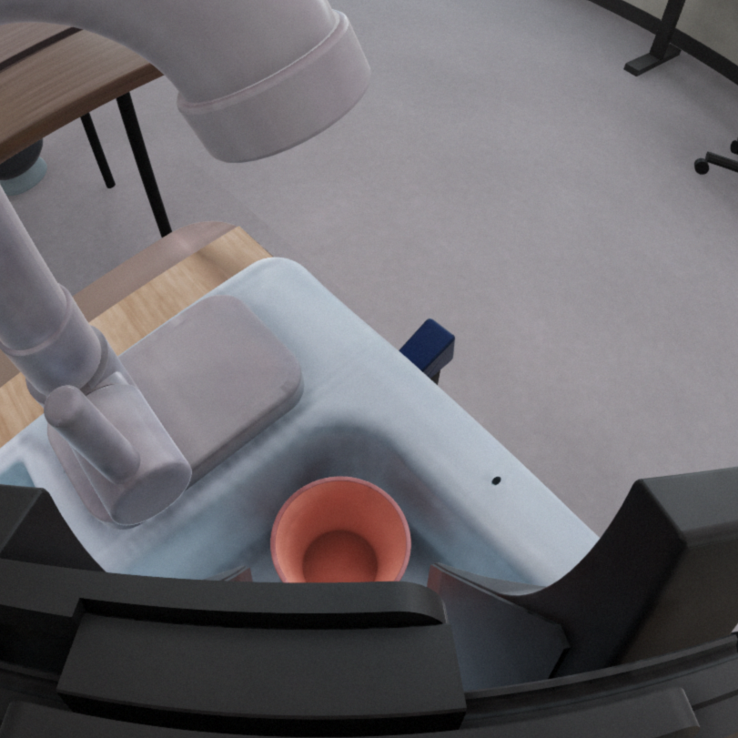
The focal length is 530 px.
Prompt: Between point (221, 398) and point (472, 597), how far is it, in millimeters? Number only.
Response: 102

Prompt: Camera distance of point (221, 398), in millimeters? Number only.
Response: 168

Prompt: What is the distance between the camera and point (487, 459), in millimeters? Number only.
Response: 174

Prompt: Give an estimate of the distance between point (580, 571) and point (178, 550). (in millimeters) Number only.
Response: 143

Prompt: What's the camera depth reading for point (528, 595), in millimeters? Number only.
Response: 80

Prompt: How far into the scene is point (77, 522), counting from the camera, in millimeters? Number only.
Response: 153

